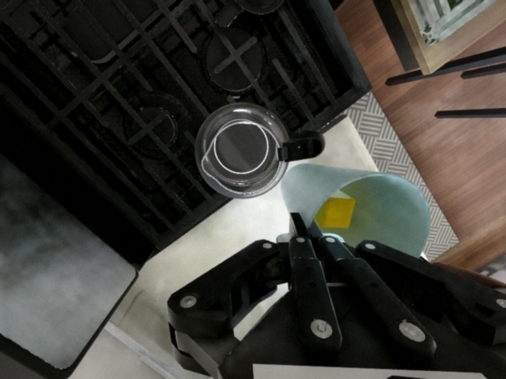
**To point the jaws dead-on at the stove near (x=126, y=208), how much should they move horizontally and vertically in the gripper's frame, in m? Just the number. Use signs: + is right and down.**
(-0.291, 0.097)

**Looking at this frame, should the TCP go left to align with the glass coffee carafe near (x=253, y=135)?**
yes

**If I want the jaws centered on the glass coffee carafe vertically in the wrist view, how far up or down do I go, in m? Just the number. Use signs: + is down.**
-0.043

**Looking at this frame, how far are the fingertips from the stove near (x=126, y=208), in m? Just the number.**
0.406

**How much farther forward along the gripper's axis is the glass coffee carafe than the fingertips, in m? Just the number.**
0.288

